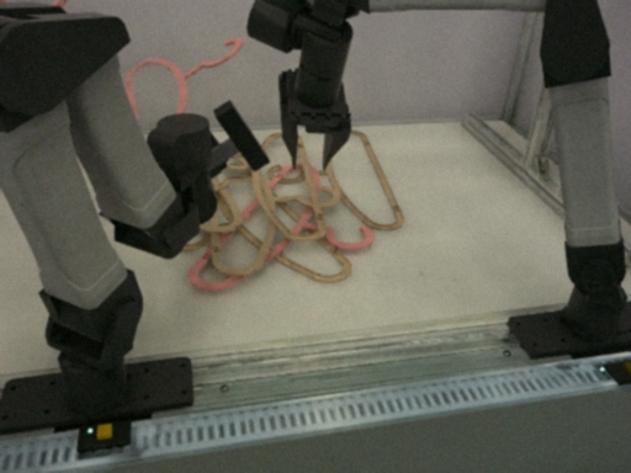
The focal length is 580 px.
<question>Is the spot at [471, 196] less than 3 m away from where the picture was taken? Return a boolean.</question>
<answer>true</answer>
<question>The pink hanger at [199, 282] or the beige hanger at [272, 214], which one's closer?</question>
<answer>the pink hanger</answer>
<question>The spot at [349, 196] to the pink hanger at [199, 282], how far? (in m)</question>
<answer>0.367 m</answer>
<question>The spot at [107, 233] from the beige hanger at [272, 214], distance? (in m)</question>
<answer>0.266 m</answer>
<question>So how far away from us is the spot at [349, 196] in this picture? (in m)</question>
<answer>1.062 m</answer>
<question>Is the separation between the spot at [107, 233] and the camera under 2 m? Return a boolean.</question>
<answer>true</answer>
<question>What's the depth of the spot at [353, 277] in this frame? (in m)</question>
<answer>0.850 m</answer>
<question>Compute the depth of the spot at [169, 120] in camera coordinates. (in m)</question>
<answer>0.639 m</answer>
